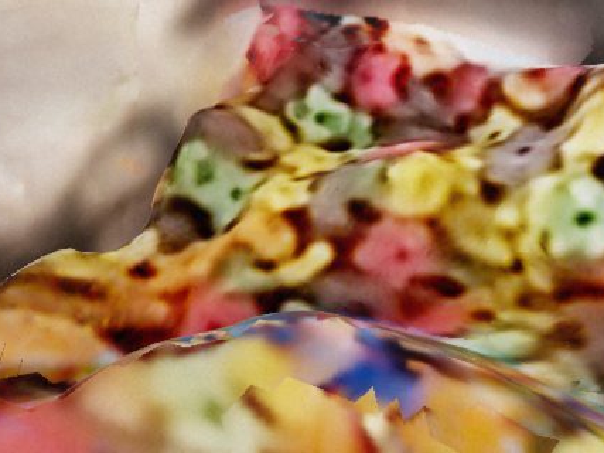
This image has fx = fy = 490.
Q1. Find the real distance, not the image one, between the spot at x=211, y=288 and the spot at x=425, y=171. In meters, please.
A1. around 0.063 m

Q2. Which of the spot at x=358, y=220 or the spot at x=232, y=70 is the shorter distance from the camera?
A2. the spot at x=358, y=220

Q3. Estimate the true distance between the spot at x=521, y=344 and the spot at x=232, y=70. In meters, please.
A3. around 0.117 m

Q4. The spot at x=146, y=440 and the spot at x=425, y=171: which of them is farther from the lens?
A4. the spot at x=425, y=171

